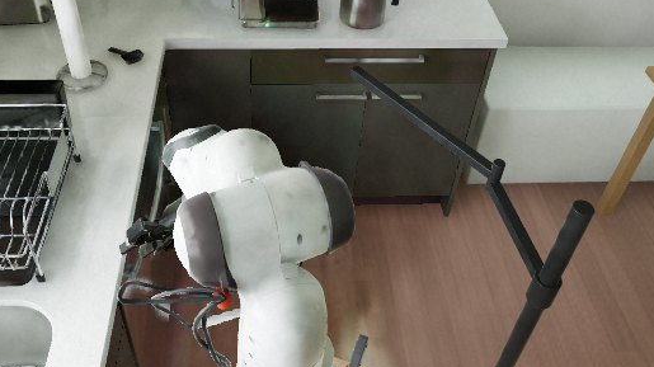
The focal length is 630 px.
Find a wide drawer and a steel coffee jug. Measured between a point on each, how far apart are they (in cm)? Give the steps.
Wide drawer: pixel (372, 61), depth ≈ 206.3 cm
Steel coffee jug: pixel (361, 14), depth ≈ 203.1 cm
Gap across the image ≈ 15.5 cm
Depth gap = 206.3 − 203.1 = 3.2 cm
Distance = √(gap across the image² + depth gap²) = √(15.5² + 3.2²) = 15.8 cm
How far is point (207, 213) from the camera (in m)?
0.696
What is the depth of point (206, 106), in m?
2.179
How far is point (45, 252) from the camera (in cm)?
134.0
